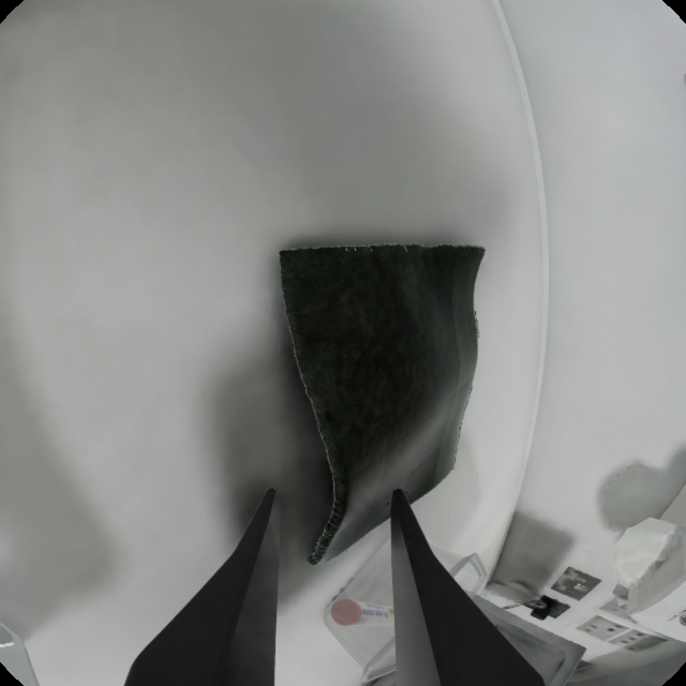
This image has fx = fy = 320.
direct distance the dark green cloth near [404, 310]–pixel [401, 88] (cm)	10.1
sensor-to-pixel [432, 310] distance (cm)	13.6
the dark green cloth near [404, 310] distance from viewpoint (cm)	12.0
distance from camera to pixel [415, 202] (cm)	13.0
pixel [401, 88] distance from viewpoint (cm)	11.1
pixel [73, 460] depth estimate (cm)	6.2
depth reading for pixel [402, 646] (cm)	6.6
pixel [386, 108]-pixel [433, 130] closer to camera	pixel [386, 108]
